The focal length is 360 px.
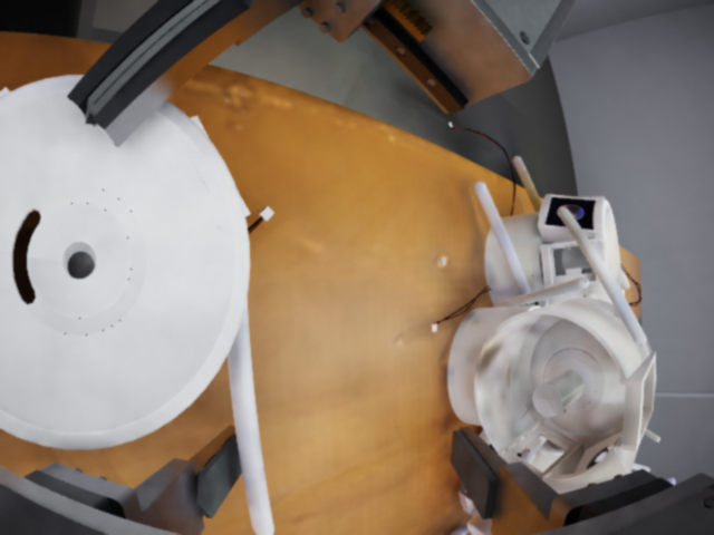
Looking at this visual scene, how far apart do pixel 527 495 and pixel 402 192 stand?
0.625ft

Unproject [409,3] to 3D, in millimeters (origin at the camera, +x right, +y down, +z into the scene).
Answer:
(16, -80, 89)

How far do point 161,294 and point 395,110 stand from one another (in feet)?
4.74

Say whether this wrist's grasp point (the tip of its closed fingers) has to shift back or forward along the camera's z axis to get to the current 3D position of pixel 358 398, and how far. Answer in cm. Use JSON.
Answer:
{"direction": "forward", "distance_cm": 6.6}

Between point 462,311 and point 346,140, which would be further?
point 462,311

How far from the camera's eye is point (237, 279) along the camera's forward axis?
0.10 meters

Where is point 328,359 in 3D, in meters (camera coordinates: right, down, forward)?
(-0.014, 0.047, 0.180)

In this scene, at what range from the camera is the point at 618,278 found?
27.8 cm

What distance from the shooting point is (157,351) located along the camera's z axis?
0.09 m

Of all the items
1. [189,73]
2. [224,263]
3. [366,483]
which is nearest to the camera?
[189,73]

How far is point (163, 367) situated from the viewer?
0.08 metres

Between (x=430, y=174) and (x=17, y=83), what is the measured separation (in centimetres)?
24.9

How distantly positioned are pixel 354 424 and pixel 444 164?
0.640 ft

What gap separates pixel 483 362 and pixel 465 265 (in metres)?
0.10

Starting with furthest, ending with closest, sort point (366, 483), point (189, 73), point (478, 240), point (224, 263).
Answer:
point (478, 240), point (366, 483), point (224, 263), point (189, 73)

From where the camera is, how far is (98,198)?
82 millimetres

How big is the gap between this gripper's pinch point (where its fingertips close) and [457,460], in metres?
0.04

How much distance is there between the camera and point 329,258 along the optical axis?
18.5 cm

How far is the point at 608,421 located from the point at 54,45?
1.078 feet

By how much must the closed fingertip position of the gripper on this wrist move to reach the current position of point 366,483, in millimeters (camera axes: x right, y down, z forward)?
(9, 60, 66)

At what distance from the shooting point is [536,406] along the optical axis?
166 mm

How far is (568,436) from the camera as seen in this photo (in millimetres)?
184

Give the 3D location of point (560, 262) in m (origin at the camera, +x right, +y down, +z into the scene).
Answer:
(0.200, -0.005, 0.318)

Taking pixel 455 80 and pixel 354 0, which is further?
pixel 455 80

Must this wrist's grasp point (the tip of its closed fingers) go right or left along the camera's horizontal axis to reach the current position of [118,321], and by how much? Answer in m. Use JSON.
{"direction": "left", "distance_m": 0.063}

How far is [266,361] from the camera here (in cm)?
15.6

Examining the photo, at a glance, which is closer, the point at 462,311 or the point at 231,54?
the point at 462,311
